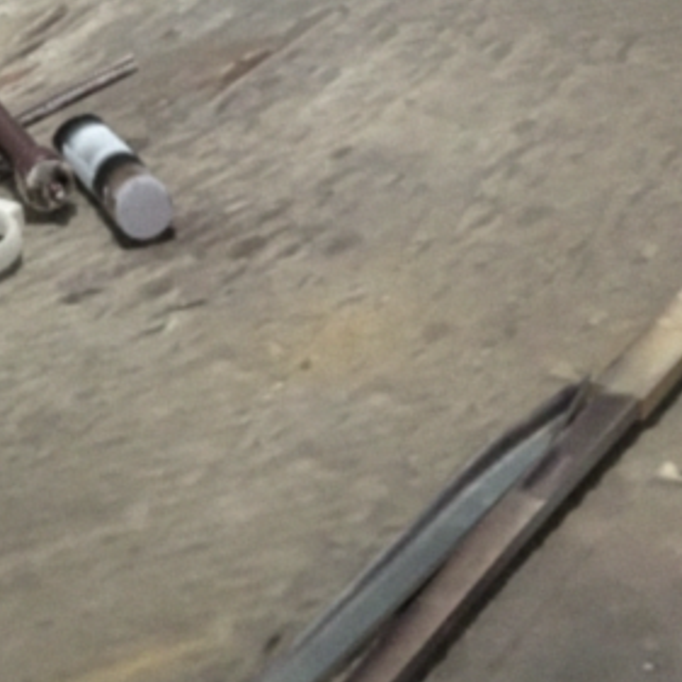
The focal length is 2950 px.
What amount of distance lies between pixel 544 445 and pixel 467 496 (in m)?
0.019

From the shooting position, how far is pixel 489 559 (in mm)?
466

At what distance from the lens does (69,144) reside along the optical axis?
0.589m

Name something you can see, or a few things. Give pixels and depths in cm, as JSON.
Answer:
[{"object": "grey tweezers", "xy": [355, 620], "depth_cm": 45.9}]

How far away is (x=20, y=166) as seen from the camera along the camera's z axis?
0.576 meters

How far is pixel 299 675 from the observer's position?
44.8cm

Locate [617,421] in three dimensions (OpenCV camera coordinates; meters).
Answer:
(0.047, 0.013, 0.497)

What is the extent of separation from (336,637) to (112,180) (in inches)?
5.64

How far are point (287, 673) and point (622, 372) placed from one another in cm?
9.5

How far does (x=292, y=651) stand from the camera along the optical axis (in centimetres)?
45.3

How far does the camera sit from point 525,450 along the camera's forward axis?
494 mm

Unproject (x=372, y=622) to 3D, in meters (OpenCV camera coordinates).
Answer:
(0.005, 0.044, 0.458)

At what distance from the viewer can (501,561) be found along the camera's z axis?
0.468 metres

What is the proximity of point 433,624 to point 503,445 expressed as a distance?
0.051 m

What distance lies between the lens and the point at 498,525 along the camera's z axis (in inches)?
18.66
